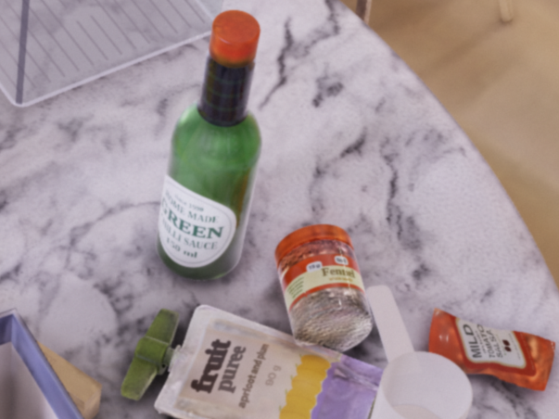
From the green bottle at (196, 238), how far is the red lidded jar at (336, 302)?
8 cm
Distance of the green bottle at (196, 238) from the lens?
118 cm
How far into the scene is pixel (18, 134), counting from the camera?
126 cm
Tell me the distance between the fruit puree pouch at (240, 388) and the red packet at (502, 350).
15 cm
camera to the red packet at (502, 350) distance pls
119 cm
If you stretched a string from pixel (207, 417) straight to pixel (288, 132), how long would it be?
22 cm
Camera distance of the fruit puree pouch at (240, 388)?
114 cm
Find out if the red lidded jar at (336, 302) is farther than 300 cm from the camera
no
